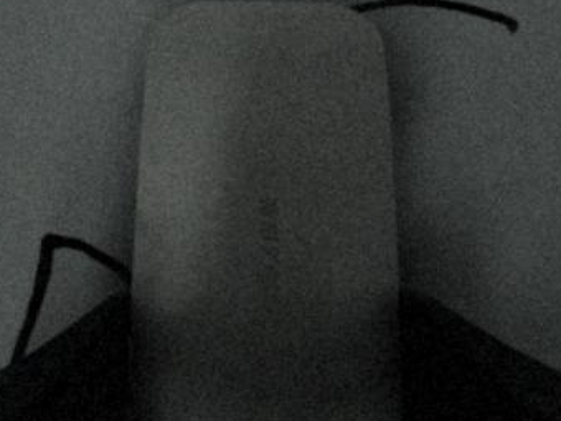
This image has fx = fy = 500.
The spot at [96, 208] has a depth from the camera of 140 millimeters.
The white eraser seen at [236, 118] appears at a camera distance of 116 millimeters.
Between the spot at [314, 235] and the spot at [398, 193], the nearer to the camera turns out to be the spot at [314, 235].
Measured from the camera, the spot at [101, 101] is 145 millimeters away.
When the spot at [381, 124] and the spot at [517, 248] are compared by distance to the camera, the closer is the spot at [381, 124].
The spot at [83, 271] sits 138 millimeters from the camera.
